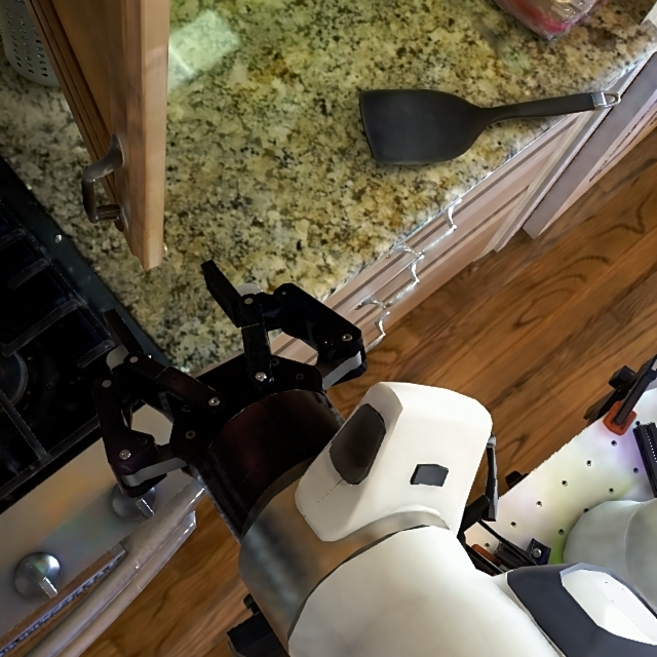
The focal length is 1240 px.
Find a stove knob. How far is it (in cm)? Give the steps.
Pixel: (33, 568)
Edges: (13, 574), (60, 574)
Size in pixels = 60 − 13 = 47 px
Physical size ≈ 4.7 cm
Depth = focal length × physical size / size in pixels = 1240 × 4.7 / 47 = 124.0 cm
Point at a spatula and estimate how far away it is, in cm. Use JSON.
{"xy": [388, 132], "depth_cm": 145.4}
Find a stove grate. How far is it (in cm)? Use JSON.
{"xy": [46, 321], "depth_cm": 133.1}
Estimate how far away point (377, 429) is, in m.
0.506
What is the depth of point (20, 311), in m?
1.378
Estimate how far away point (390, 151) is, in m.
1.448
